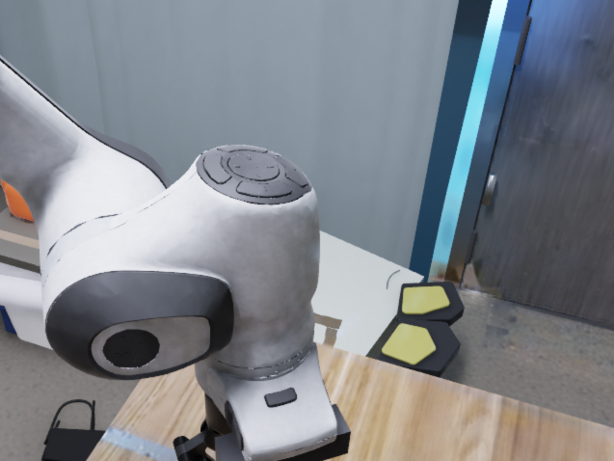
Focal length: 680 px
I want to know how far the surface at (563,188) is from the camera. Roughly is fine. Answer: roughly 2.0 metres
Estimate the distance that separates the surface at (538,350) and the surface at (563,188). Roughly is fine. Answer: roughly 0.5 metres
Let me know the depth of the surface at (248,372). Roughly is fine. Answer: roughly 0.5 metres
